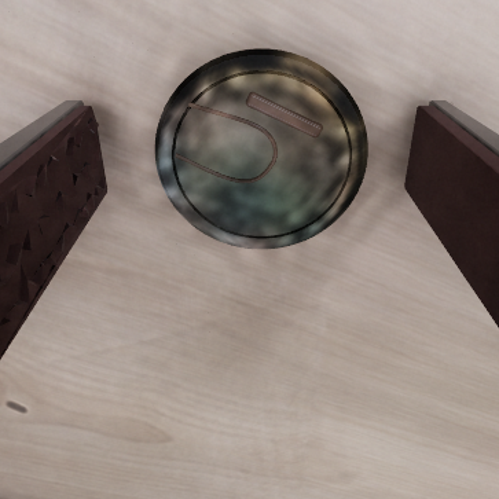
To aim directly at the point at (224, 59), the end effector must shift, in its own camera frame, up.
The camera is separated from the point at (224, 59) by 93 millimeters.
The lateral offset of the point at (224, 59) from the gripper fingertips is 7 millimeters left.
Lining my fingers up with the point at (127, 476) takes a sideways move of 49 millimeters left.
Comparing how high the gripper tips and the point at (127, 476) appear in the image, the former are higher.
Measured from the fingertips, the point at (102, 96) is 36 millimeters away.
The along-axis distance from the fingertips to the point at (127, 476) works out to 6 millimeters.
